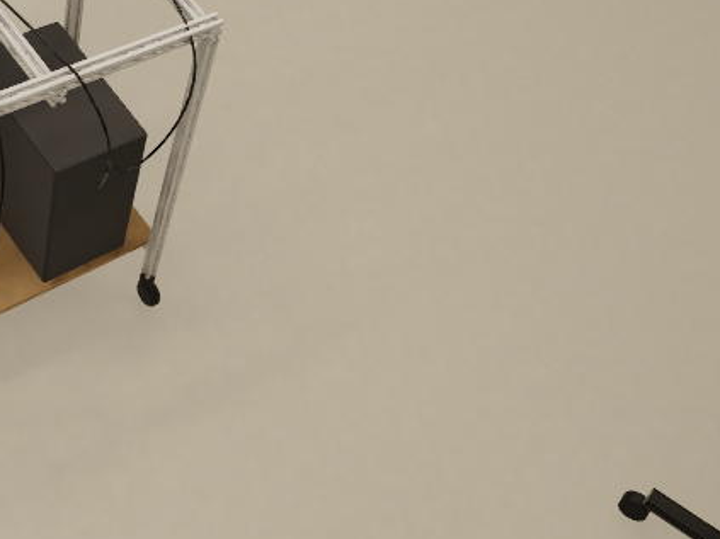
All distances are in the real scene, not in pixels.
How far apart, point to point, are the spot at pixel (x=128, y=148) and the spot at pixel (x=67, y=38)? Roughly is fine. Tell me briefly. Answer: I get 0.2 metres.
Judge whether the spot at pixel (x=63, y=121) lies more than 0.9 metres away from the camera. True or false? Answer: true
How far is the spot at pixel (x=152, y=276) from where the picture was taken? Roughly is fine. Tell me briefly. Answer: Its depth is about 2.0 metres.
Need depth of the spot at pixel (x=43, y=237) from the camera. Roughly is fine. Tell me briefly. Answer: The spot at pixel (x=43, y=237) sits about 1.7 metres away.
